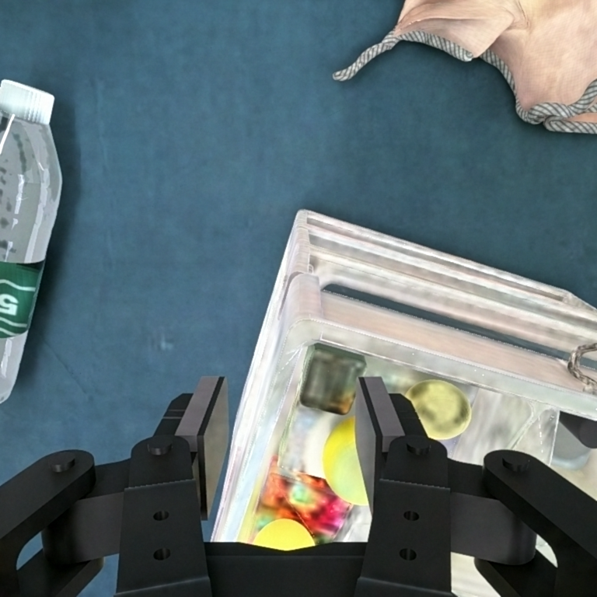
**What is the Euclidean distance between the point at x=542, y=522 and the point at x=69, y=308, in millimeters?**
~390 millimeters

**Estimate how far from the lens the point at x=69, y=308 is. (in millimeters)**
~423 millimeters

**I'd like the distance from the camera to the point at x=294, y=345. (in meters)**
~0.175 meters

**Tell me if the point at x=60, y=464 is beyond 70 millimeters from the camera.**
Yes

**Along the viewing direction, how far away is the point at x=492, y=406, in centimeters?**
~21.1 centimeters

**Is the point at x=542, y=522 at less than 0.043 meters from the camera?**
No

